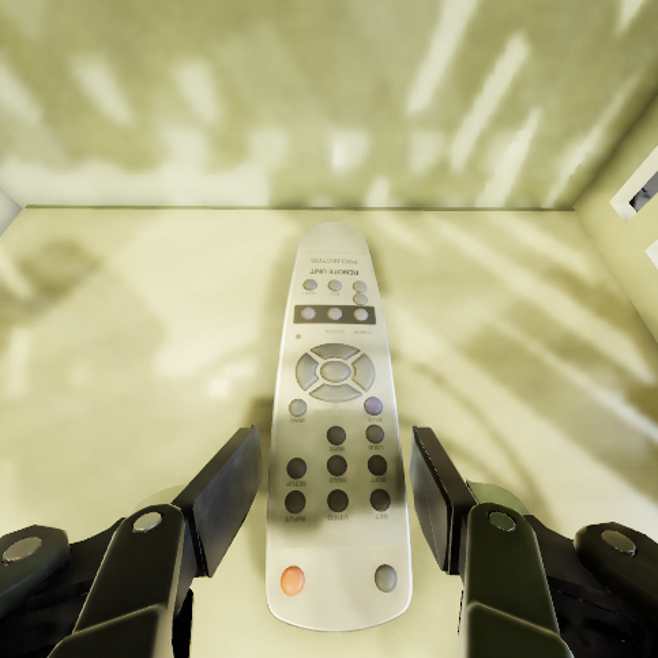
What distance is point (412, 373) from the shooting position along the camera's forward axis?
135 mm

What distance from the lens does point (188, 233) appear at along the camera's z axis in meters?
0.193

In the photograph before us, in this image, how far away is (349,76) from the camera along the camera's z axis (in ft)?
0.477

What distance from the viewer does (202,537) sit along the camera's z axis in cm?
6.8

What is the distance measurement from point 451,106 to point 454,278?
86 mm

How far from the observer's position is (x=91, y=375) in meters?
0.144

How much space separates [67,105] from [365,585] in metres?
0.246

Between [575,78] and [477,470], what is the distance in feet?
0.621

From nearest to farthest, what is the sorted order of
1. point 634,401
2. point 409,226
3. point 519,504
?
1. point 519,504
2. point 634,401
3. point 409,226

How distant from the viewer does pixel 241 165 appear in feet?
0.602

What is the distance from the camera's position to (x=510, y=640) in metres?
0.032

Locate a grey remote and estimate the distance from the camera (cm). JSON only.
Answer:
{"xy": [341, 515], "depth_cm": 9.3}

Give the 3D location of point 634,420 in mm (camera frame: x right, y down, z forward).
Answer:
(136, 41, 118)

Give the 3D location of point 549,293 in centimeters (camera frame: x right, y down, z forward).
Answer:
(12.5, -1.9, 15.7)

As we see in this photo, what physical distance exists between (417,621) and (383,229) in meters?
0.186

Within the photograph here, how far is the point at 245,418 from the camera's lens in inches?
5.06

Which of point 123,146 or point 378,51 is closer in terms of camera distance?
point 378,51

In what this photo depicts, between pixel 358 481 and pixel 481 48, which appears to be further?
pixel 481 48
